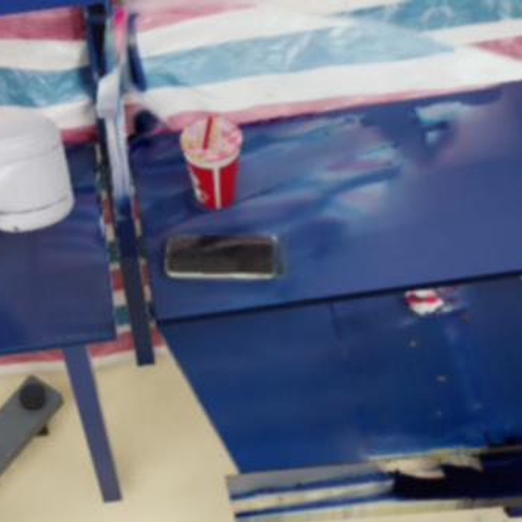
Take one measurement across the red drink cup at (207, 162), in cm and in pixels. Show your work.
Actual size ~ 7.8 cm
Edges: (187, 162), (238, 162)
Apparent size = 238 - 187 = 51 px
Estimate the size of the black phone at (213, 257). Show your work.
Actual size ~ 16.7 cm
Edges: (166, 257), (274, 257)
Apparent size = 274 - 166 = 108 px
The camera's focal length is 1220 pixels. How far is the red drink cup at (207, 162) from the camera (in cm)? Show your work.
Depth = focal length * actual size / apparent size = 1220 * 7.8 / 51 = 186.6 cm
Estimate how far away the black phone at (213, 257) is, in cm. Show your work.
Depth = focal length * actual size / apparent size = 1220 * 16.7 / 108 = 188.6 cm
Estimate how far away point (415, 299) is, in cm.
236.9
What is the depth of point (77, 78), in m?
1.952
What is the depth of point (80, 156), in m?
2.036
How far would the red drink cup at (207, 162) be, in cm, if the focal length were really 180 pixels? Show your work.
Depth = focal length * actual size / apparent size = 180 * 7.8 / 51 = 27.5 cm
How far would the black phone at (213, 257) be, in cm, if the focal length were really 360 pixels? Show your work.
Depth = focal length * actual size / apparent size = 360 * 16.7 / 108 = 55.7 cm
